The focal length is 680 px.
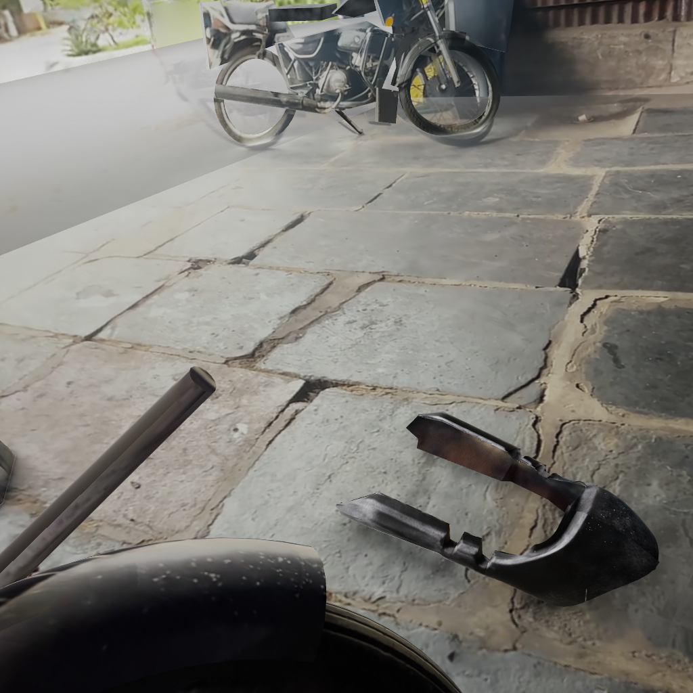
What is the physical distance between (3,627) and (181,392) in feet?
0.623

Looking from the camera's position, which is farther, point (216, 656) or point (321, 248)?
point (321, 248)

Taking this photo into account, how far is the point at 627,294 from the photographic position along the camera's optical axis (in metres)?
2.017

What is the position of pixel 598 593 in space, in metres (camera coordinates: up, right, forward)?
(-0.381, 0.389, 1.050)

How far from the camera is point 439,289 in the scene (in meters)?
2.234

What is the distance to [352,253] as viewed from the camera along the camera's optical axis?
2.631m

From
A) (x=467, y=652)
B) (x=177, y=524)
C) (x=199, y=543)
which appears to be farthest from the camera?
(x=177, y=524)

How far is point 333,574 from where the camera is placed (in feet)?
4.097

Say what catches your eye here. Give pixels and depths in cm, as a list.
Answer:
- black mudguard (591, 554): 105.6 cm

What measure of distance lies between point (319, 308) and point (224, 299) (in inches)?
15.56

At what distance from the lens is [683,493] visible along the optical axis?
129.8 cm

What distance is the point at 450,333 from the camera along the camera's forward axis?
196.8 centimetres

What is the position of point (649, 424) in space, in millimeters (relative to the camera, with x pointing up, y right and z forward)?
(-171, 663, 1487)

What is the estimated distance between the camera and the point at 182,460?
1623 millimetres

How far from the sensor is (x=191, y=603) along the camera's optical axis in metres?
0.456

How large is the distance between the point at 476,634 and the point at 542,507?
12.58 inches

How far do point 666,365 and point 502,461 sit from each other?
598 millimetres

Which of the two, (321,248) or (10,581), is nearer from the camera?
(10,581)
